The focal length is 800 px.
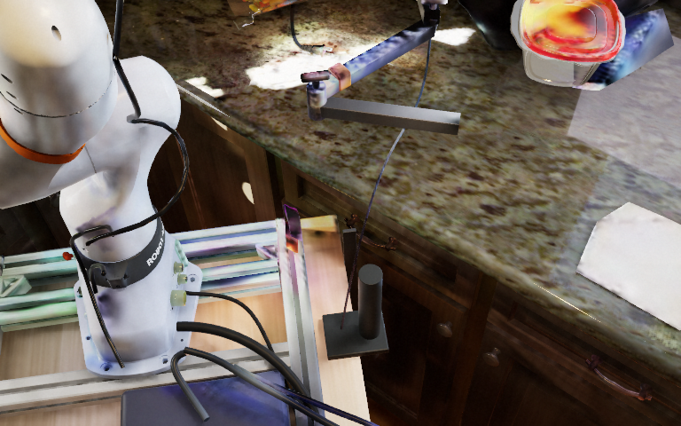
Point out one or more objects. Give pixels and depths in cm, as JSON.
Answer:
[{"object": "power cable", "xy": [316, 49], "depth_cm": 134.5}, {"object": "container", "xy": [567, 69], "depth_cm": 125.5}]

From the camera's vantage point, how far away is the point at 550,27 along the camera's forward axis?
1249 millimetres

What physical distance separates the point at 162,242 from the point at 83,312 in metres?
0.174

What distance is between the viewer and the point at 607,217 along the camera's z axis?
114.9 centimetres

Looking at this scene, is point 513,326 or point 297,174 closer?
point 513,326

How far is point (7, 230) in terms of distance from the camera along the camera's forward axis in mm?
1350

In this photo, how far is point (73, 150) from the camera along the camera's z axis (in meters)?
0.814

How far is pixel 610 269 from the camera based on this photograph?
1.100m

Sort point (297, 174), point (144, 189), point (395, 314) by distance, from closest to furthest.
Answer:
point (144, 189) < point (297, 174) < point (395, 314)

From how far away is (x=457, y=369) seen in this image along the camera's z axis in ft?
4.975

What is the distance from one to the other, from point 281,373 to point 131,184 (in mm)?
326

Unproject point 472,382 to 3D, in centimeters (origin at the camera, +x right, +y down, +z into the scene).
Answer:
(24.2, 31.2, 146.6)

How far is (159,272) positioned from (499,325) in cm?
53.7

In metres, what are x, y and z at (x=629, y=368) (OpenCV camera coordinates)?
(0.410, 0.221, 1.135)

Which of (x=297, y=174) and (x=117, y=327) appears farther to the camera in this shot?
(x=297, y=174)

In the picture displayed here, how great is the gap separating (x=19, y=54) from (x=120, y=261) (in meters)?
0.450

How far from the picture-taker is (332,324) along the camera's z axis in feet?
3.848

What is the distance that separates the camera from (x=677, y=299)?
107.1 cm
